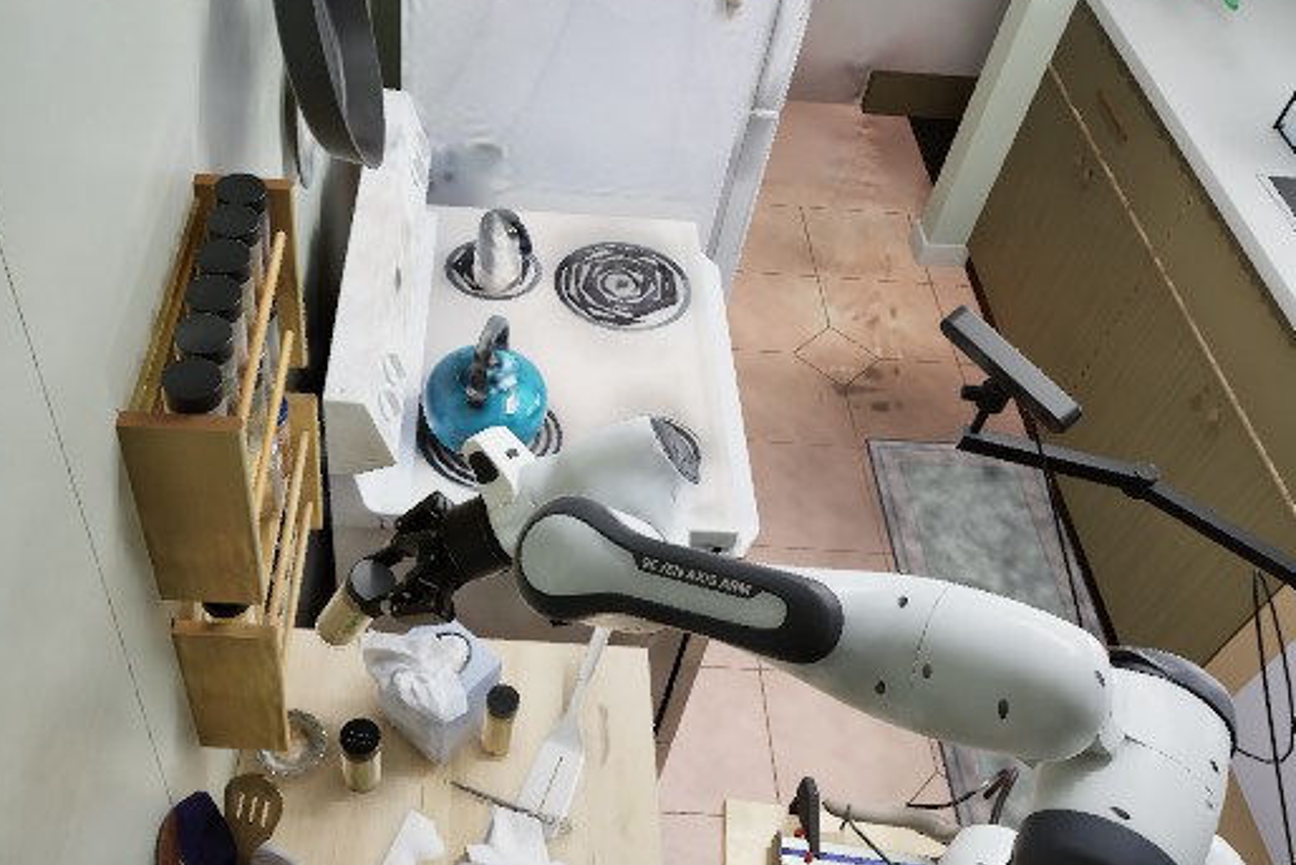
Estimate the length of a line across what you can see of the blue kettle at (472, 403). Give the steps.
Actual span ≈ 19.3 cm
Edges: (431, 430), (534, 364)
Apparent span = √((534 - 431)² + (430 - 364)²) = 122 px
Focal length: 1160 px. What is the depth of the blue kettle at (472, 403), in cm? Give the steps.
Distance from the camera = focal length · actual span / apparent span = 1160 · 19.3 / 122 = 183.5 cm
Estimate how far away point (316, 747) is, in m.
1.471
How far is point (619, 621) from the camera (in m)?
0.928
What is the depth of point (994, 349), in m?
1.257
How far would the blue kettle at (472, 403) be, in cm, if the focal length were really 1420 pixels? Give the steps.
Distance from the camera = focal length · actual span / apparent span = 1420 · 19.3 / 122 = 224.6 cm
